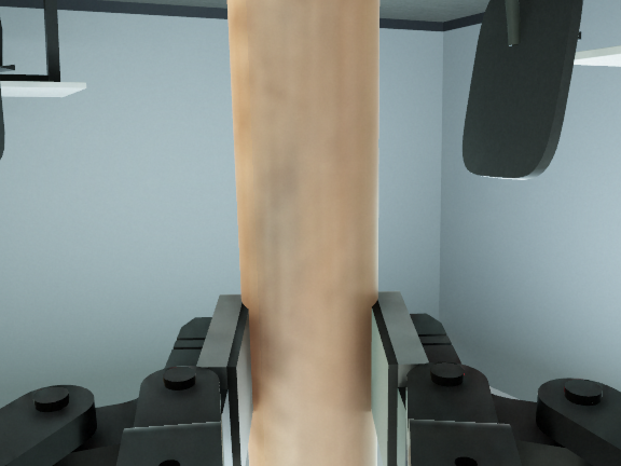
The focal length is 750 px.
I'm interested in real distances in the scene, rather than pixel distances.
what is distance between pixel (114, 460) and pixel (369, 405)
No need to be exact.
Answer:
approx. 6 centimetres
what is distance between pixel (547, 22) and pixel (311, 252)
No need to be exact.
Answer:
approx. 201 centimetres
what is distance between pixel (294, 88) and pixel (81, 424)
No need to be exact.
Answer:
approx. 6 centimetres
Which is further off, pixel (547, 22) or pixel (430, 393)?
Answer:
pixel (547, 22)
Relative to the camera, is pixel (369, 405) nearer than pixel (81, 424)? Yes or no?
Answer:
no
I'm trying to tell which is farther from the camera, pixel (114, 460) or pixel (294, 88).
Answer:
pixel (294, 88)
